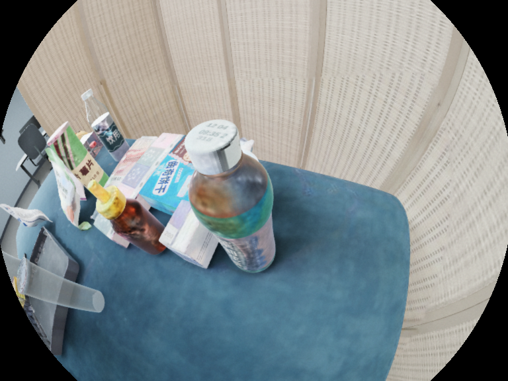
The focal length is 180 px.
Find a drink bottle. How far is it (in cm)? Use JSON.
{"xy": [236, 224], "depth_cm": 10.9}
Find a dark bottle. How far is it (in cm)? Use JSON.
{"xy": [147, 227], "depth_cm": 21.2}
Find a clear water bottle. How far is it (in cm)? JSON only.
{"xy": [113, 136], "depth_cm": 35.6}
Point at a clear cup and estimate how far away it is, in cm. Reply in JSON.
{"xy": [86, 303], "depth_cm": 15.6}
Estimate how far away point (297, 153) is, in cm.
98.5
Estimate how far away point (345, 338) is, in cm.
16.1
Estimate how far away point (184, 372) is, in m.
0.143
